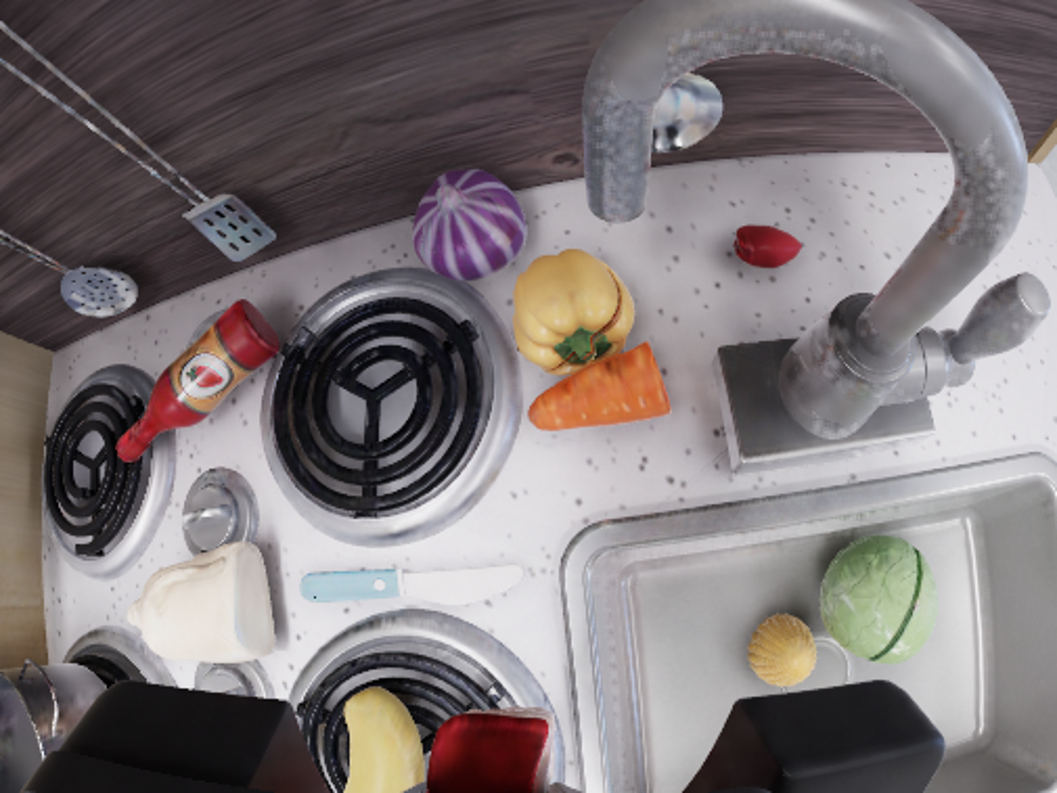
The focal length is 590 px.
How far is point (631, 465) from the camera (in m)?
0.245
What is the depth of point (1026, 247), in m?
0.207
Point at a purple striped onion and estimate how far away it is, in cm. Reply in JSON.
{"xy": [474, 206], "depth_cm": 22.9}
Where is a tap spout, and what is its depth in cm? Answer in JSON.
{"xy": [626, 70], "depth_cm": 9.1}
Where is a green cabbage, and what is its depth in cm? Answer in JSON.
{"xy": [857, 591], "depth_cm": 22.9}
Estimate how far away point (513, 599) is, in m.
0.249
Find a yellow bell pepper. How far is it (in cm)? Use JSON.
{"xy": [578, 306], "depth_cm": 21.2}
